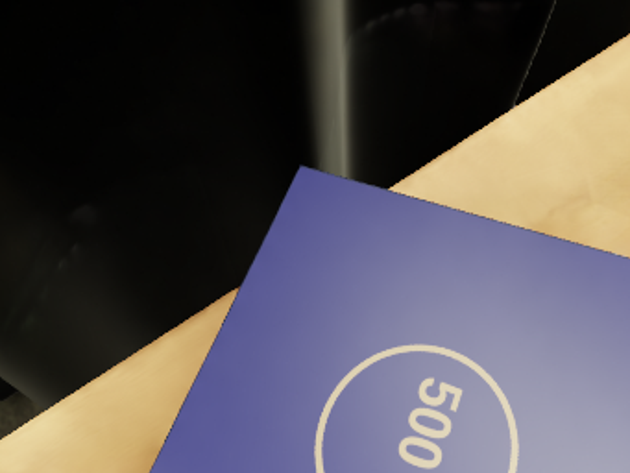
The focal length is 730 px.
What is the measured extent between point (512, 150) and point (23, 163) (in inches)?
11.63

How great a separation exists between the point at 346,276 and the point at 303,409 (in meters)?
0.055

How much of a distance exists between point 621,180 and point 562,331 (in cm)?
20.0

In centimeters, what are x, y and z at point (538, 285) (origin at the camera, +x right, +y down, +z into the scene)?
(8.7, 1.9, 27.5)

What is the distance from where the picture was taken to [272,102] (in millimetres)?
412

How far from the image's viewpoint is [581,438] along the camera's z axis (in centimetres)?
24.6

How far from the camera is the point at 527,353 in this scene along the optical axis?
263 millimetres

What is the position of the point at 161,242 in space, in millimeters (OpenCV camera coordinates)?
(-123, 6, 617)

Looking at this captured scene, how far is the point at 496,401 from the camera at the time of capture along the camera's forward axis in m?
0.257

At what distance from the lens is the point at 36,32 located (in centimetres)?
38.9

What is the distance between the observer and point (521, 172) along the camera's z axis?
44.0 centimetres

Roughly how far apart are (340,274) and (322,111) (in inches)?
7.39

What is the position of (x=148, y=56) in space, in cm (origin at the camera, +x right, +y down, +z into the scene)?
(-8.9, -9.8, 41.5)

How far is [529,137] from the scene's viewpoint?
0.452m

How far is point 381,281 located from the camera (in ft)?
0.939

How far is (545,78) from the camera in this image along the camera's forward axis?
1.333 metres
